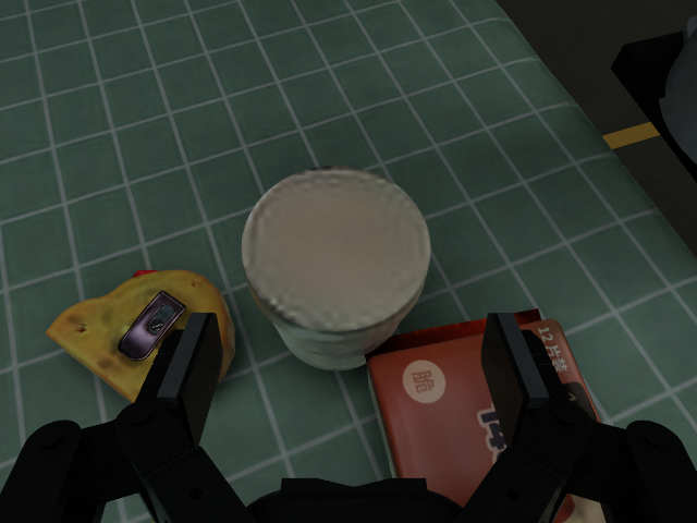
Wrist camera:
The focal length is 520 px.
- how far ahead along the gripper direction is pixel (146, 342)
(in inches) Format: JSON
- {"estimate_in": 1.8}
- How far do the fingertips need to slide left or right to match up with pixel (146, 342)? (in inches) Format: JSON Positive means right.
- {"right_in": -3.7}
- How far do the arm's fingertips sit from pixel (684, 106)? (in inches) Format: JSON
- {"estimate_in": 10.9}
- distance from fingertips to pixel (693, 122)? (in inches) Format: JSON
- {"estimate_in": 10.6}
